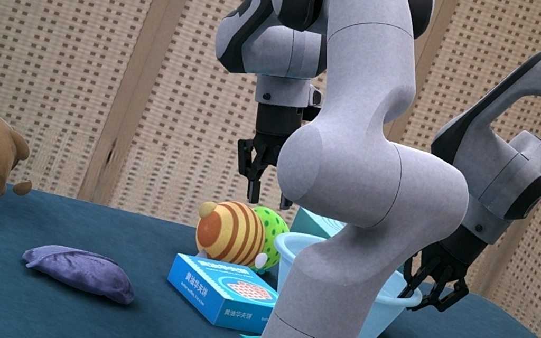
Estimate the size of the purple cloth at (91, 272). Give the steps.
Actual size ≈ 15.9 cm
Edge pixels: (27, 250), (132, 286)
Size in the image = √((132 - 27)² + (286 - 250)²) = 111 px
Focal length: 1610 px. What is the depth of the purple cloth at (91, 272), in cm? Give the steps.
Depth = focal length × actual size / size in the image = 1610 × 15.9 / 111 = 230.6 cm
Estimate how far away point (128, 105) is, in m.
3.34
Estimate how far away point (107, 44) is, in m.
3.28
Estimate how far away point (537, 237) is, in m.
3.62
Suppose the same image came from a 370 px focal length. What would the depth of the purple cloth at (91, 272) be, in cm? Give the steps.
Depth = focal length × actual size / size in the image = 370 × 15.9 / 111 = 53.0 cm
